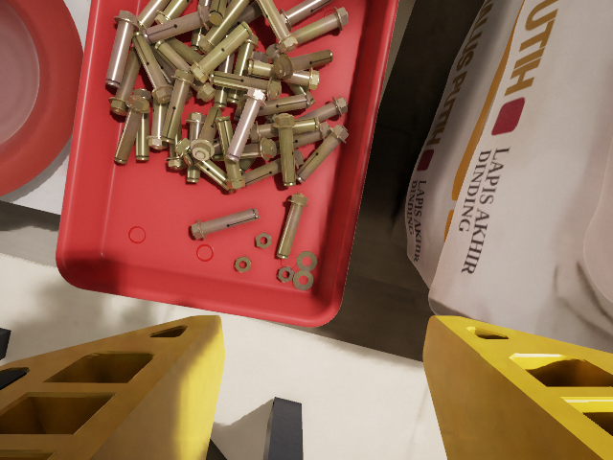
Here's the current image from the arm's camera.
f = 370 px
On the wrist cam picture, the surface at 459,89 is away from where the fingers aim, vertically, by 15 millimetres up.
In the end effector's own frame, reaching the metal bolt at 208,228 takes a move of 89 millimetres to the left, 88 millimetres down and 228 millimetres forward.
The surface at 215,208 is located 274 millimetres from the end effector's fingertips.
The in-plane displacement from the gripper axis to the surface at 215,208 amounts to 87 millimetres to the left and 78 millimetres down.
